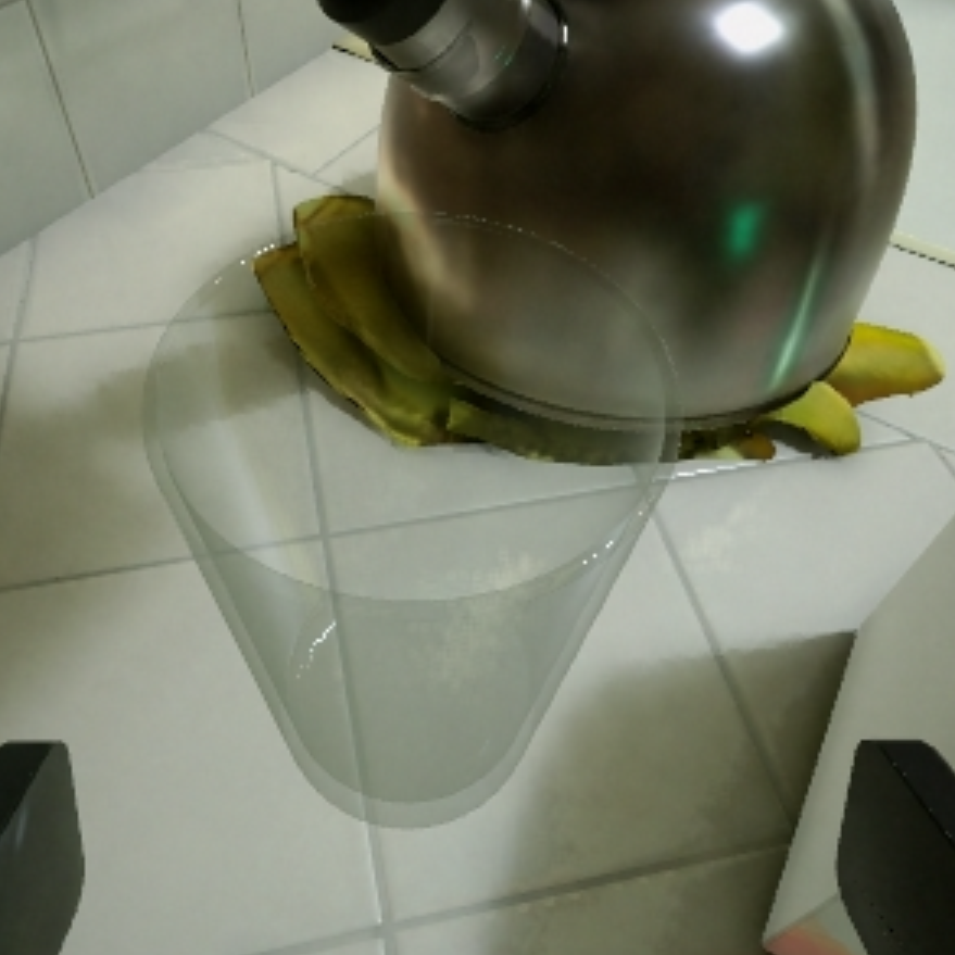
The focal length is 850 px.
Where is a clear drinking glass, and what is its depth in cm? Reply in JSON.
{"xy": [392, 379], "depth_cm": 19.5}
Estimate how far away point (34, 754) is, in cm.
8.7
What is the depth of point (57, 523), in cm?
27.4
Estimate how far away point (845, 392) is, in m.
0.313
